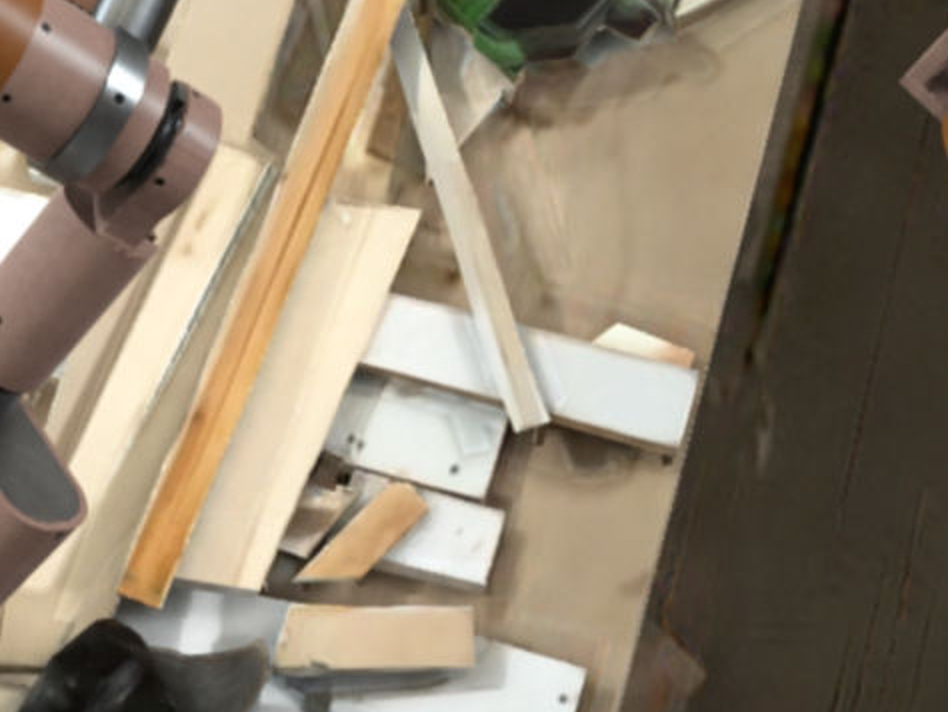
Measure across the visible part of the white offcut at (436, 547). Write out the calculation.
Physical span ≈ 5.7 cm
Endpoints: (427, 581), (451, 496)
Apparent span = sqrt((451 - 427)^2 + (581 - 496)^2) = 88 px
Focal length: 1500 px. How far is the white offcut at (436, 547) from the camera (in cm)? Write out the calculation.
Depth = focal length * physical span / apparent span = 1500 * 5.7 / 88 = 97.2 cm
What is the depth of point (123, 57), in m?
0.51
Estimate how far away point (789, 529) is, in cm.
170.1
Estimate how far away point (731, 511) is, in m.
1.71
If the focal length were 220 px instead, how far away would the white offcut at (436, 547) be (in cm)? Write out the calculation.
Depth = focal length * physical span / apparent span = 220 * 5.7 / 88 = 14.2 cm
